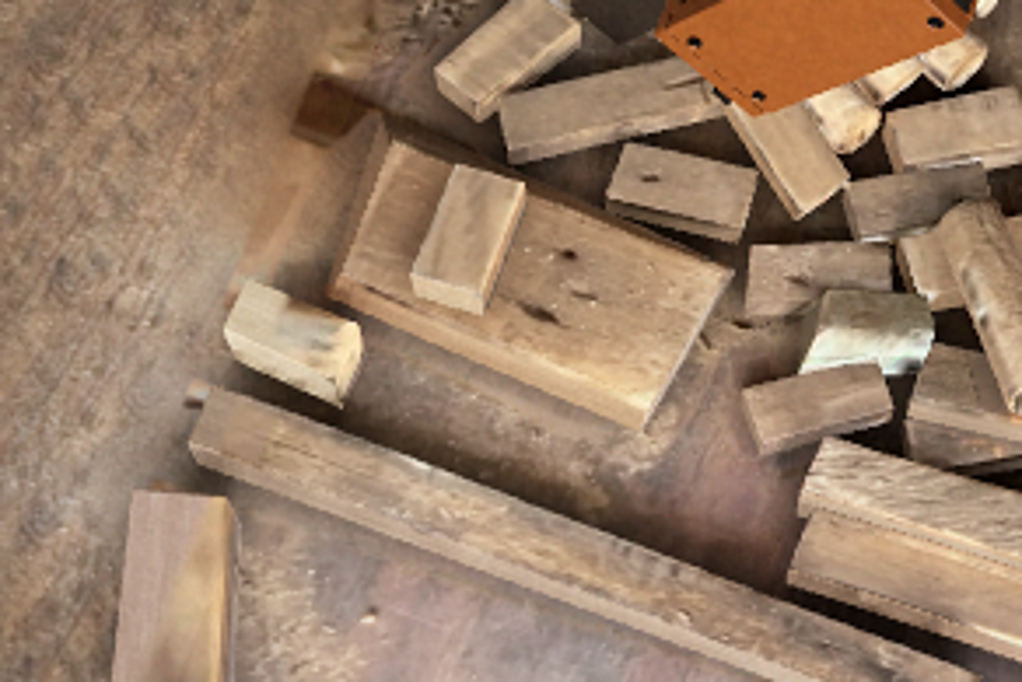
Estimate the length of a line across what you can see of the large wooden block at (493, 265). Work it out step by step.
True size ≈ 12.3 cm
Endpoints: (354, 203), (688, 352)
Apparent size = √((688 - 354)² + (352 - 203)²) = 366 px
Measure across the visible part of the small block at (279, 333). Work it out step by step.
True size ≈ 4.5 cm
Endpoints: (231, 312), (359, 370)
Apparent size = √((359 - 231)² + (370 - 312)²) = 141 px
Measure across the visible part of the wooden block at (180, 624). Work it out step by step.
True size ≈ 3.4 cm
Endpoints: (119, 621), (234, 627)
Apparent size = √((234 - 119)² + (627 - 621)²) = 115 px
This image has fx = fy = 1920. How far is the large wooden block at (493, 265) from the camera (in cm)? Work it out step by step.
Distance = focal length · true size / apparent size = 1920 · 12.3 / 366 = 64.5 cm
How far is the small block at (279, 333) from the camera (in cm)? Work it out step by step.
Distance = focal length · true size / apparent size = 1920 · 4.5 / 141 = 61.3 cm
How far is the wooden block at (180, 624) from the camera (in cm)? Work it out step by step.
Distance = focal length · true size / apparent size = 1920 · 3.4 / 115 = 56.8 cm
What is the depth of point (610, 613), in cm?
60.0
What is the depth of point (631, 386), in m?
0.61
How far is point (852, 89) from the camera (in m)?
0.65
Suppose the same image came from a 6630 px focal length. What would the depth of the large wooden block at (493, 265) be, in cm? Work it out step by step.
Distance = focal length · true size / apparent size = 6630 · 12.3 / 366 = 222.8 cm
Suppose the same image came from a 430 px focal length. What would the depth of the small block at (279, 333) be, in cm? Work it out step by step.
Distance = focal length · true size / apparent size = 430 · 4.5 / 141 = 13.7 cm
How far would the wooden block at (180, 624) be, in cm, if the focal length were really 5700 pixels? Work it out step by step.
Distance = focal length · true size / apparent size = 5700 · 3.4 / 115 = 168.5 cm
